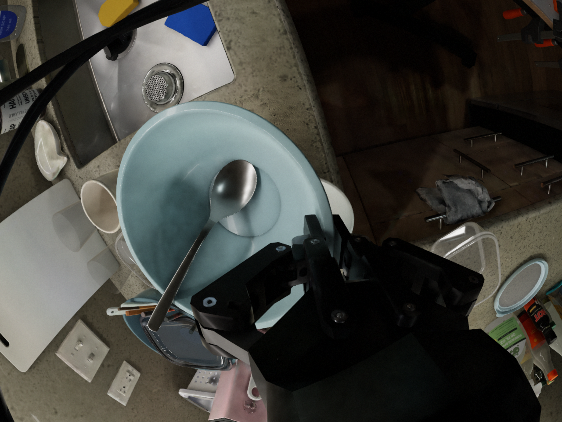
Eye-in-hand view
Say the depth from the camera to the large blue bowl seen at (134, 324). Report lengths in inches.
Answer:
17.9
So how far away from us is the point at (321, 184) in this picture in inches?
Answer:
5.4
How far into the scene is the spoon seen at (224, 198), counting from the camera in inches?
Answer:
9.1
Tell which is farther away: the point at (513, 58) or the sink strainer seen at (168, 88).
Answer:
point at (513, 58)
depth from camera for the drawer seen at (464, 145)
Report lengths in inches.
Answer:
29.6
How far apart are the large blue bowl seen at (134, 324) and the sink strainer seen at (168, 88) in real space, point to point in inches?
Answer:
20.6
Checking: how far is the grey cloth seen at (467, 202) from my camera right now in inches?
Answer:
16.1
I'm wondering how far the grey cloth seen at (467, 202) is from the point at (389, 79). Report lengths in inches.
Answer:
32.3
